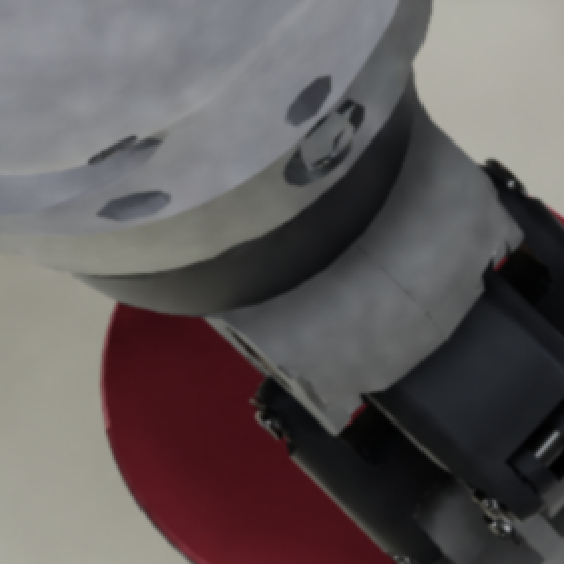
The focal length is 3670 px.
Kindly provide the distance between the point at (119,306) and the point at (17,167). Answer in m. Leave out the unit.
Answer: 0.243
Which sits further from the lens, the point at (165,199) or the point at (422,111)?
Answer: point at (422,111)
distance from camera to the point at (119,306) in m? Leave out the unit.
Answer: 0.600
